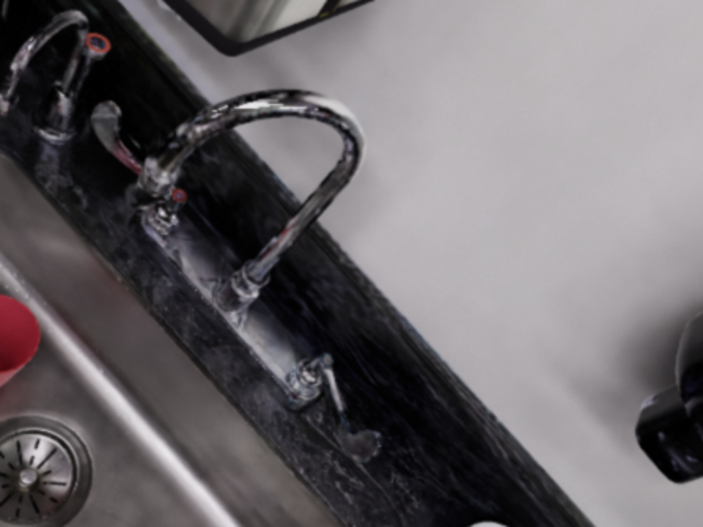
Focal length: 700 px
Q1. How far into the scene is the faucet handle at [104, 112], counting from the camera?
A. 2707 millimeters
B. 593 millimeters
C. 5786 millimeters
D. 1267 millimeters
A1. B

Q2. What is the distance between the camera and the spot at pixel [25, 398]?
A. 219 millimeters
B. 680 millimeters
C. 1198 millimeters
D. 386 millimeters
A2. B

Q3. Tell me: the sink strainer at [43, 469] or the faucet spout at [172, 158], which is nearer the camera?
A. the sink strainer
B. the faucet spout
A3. B

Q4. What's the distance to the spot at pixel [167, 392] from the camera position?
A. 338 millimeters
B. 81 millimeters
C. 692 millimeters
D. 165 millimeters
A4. C

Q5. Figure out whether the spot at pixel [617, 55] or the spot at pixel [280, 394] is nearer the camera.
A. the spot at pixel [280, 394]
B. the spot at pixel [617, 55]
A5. B

